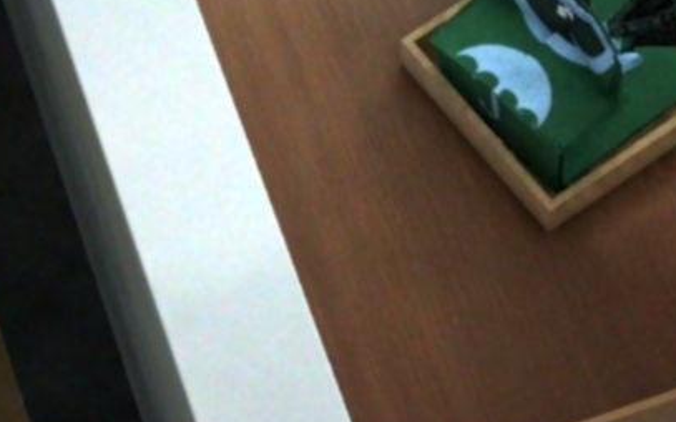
How far off is the box @ x=612, y=165 from whoever took this picture? Give it in feet. Digits only.
Answer: 7.5
If you measured straight from pixel x=142, y=226 to the box @ x=612, y=165 with a ruler, what would you get? Give it in feet. Digits only.
Answer: 1.8
What's the depth to pixel x=530, y=115? Give it in feet. Digits only.
Answer: 7.4
Estimate the camera's range to pixel x=142, y=226. Give it in feet. Digits only.
Answer: 6.2
Roughly how far is pixel x=530, y=115 from pixel x=533, y=12 in the actual scene? Give it in feet. Digits only.
Answer: 0.3
Judging by depth only, is pixel x=608, y=82 nearer to the viewer than pixel x=53, y=319? Yes or no?
Answer: yes
Find the distance between pixel x=583, y=381 and pixel x=53, y=319. Give it in feet. Digits only.
Answer: 3.4
Find the depth of pixel x=583, y=381. Give it in feet. Digits only.
Answer: 7.3
